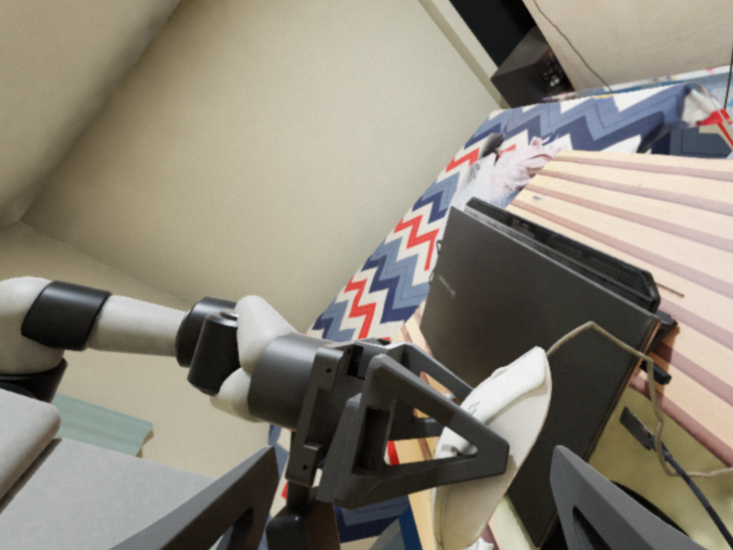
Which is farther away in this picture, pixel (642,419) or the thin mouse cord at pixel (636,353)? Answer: Pixel (642,419) is the farther one.
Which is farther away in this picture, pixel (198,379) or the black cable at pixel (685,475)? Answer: That's pixel (198,379).
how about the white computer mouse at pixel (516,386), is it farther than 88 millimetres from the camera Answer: Yes
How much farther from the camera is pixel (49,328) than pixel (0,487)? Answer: Approximately 101 millimetres.
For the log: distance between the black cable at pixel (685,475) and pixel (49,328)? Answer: Around 663 millimetres, point to point.
